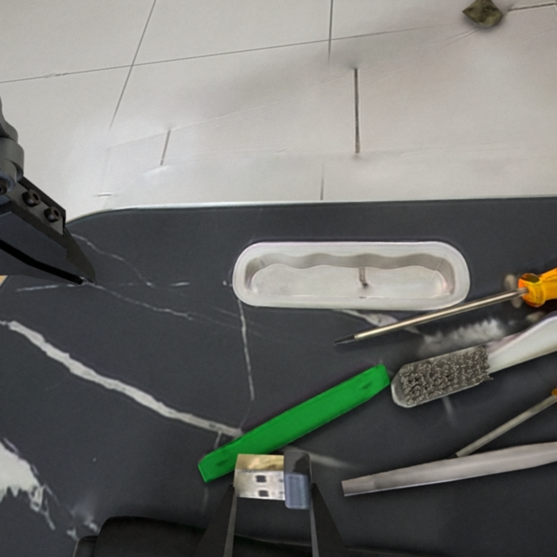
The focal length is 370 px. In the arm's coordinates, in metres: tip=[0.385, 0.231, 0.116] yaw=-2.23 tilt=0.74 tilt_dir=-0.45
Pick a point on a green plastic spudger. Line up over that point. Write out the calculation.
Green plastic spudger: pixel (328, 402)
Going straight down, the gripper lands at: (298, 473)
Gap right in the picture: about 0.014 m
Gap up in the picture: about 0.027 m
Picture right, in the arm's axes = (cos(yaw), sin(yaw)) = (cos(-2.23), sin(-2.23)) = (-0.612, -0.790)
Picture up, in the arm's axes = (-sin(yaw), cos(yaw)) = (0.790, -0.612)
Move = gap right * picture right + gap up * picture up = 0.014 * (-0.612, -0.790) + 0.027 * (0.790, -0.612) = (0.013, -0.028) m
Target = tip + move = (0.385, 0.231) + (0.013, -0.028) = (0.398, 0.203) m
Length of the move = sqrt(0.013^2 + (-0.028)^2) = 0.031 m
Already lined up (within 0.02 m)? 0.031 >= 0.02, so no
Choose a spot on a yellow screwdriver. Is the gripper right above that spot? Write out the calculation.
Yellow screwdriver: pixel (546, 285)
Going straight down, the gripper lands at: (298, 473)
Gap right in the picture: about 0.105 m
Gap up in the picture: about 0.070 m
Picture right, in the arm's axes = (cos(yaw), sin(yaw)) = (cos(-2.23), sin(-2.23)) = (-0.612, -0.790)
Picture up, in the arm's axes = (-sin(yaw), cos(yaw)) = (0.790, -0.612)
Move = gap right * picture right + gap up * picture up = 0.105 * (-0.612, -0.790) + 0.070 * (0.790, -0.612) = (-0.009, -0.126) m
Target = tip + move = (0.385, 0.231) + (-0.009, -0.126) = (0.376, 0.105) m
Length of the move = sqrt((-0.009)^2 + (-0.126)^2) = 0.126 m
Lined up (within 0.02 m)? 0.126 >= 0.02, so no
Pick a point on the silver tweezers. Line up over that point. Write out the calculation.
Silver tweezers: pixel (451, 469)
Going straight down, the gripper lands at: (298, 473)
Gap right in the picture: about 0.059 m
Gap up in the picture: about 0.003 m
Picture right, in the arm's axes = (cos(yaw), sin(yaw)) = (cos(-2.23), sin(-2.23)) = (-0.612, -0.790)
Picture up, in the arm's axes = (-sin(yaw), cos(yaw)) = (0.790, -0.612)
Move = gap right * picture right + gap up * picture up = 0.059 * (-0.612, -0.790) + 0.003 * (0.790, -0.612) = (-0.034, -0.048) m
Target = tip + move = (0.385, 0.231) + (-0.034, -0.048) = (0.351, 0.183) m
Length of the move = sqrt((-0.034)^2 + (-0.048)^2) = 0.059 m
Already lined up (within 0.02 m)? 0.059 >= 0.02, so no
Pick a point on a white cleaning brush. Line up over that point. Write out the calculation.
White cleaning brush: pixel (431, 372)
Going straight down, the gripper lands at: (298, 473)
Gap right in the picture: about 0.057 m
Gap up in the picture: about 0.038 m
Picture right, in the arm's axes = (cos(yaw), sin(yaw)) = (cos(-2.23), sin(-2.23)) = (-0.612, -0.790)
Picture up, in the arm's axes = (-sin(yaw), cos(yaw)) = (0.790, -0.612)
Move = gap right * picture right + gap up * picture up = 0.057 * (-0.612, -0.790) + 0.038 * (0.790, -0.612) = (-0.005, -0.068) m
Target = tip + move = (0.385, 0.231) + (-0.005, -0.068) = (0.380, 0.163) m
Length of the move = sqrt((-0.005)^2 + (-0.068)^2) = 0.068 m
Already lined up (within 0.02 m)? 0.068 >= 0.02, so no
